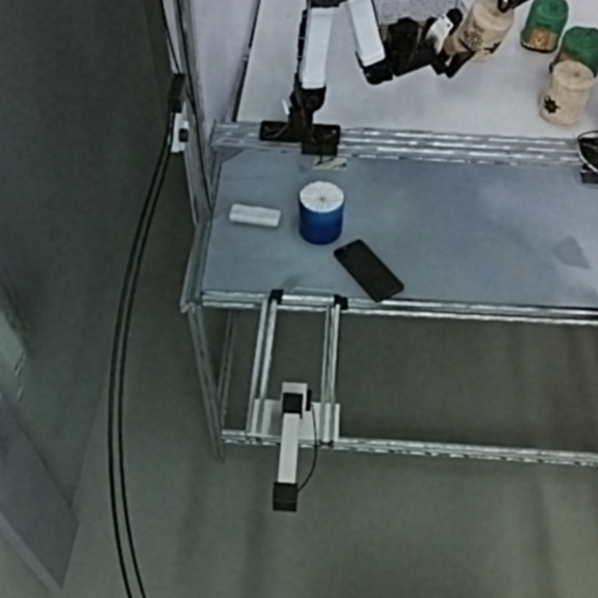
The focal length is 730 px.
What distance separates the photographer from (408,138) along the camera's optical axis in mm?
1886

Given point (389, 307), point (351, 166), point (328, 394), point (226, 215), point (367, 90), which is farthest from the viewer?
point (367, 90)

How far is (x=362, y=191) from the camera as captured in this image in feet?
5.84

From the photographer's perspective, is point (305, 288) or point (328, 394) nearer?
point (328, 394)

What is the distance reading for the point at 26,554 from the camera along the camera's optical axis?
1671 millimetres

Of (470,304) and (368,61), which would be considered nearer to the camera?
(470,304)

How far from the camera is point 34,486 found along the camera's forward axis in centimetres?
167.5

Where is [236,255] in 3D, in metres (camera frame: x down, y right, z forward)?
(-0.096, -0.140, 1.643)

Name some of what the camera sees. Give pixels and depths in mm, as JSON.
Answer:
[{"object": "beige cylinder", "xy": [483, 37], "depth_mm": 1805}, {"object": "toilet roll", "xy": [315, 212], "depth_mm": 1586}, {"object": "phone", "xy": [373, 276], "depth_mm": 1590}]

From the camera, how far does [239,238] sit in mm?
1676

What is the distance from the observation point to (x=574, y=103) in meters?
1.89

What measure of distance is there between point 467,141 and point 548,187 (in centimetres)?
23.5

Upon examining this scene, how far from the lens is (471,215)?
1.73m

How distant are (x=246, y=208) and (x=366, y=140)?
0.39 meters

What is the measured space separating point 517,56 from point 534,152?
43.6 cm

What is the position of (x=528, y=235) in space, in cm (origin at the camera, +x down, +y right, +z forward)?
(-14.5, 52.5, 169.2)

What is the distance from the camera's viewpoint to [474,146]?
1.88 m

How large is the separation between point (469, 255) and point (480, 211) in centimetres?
14.9
